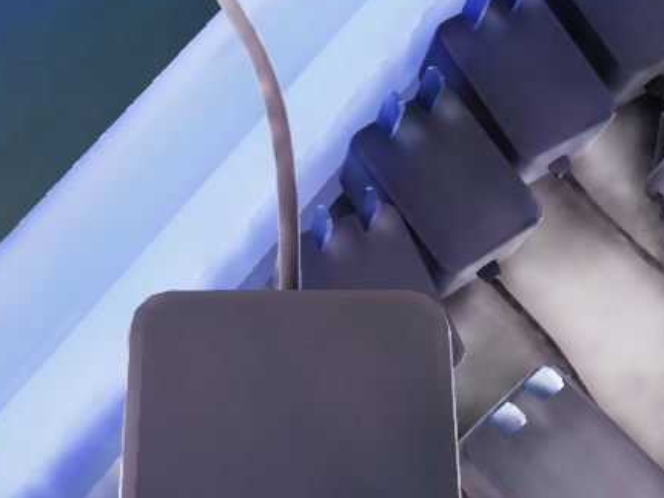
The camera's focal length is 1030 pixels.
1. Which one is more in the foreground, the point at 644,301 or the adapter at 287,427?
adapter at 287,427
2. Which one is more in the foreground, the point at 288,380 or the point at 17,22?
point at 288,380
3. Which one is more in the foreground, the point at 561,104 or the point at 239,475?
point at 239,475
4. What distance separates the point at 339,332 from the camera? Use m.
0.105
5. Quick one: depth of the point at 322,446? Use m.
0.100
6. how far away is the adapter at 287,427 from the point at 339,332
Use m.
0.011
